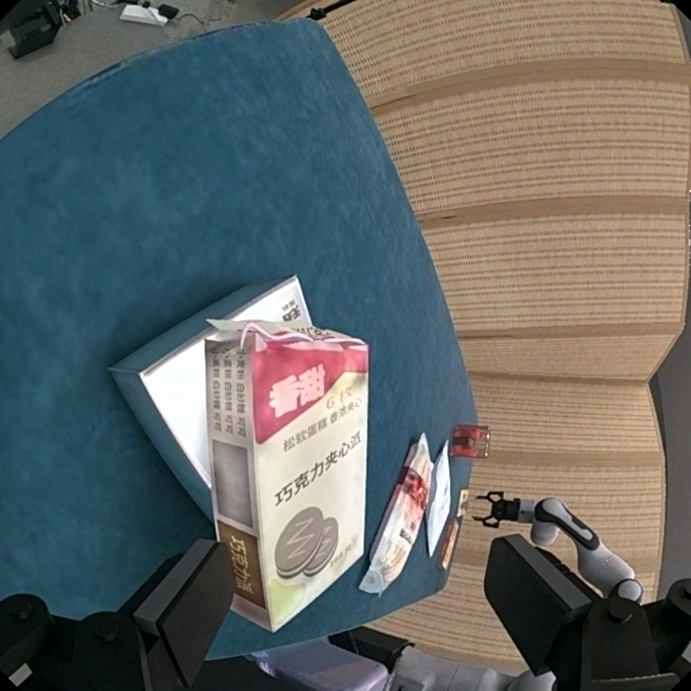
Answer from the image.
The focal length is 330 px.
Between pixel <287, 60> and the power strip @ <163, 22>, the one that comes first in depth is pixel <287, 60>.
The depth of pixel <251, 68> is 8.6 in.
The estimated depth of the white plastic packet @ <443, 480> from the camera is 24.9 in.
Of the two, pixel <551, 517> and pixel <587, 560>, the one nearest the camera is pixel <587, 560>.
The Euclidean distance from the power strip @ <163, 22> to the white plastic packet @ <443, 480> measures 70.0 in.
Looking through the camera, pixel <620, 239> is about 34.7 in away.
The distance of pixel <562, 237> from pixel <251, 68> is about 47.6 in.
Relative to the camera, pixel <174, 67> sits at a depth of 6.1 in.
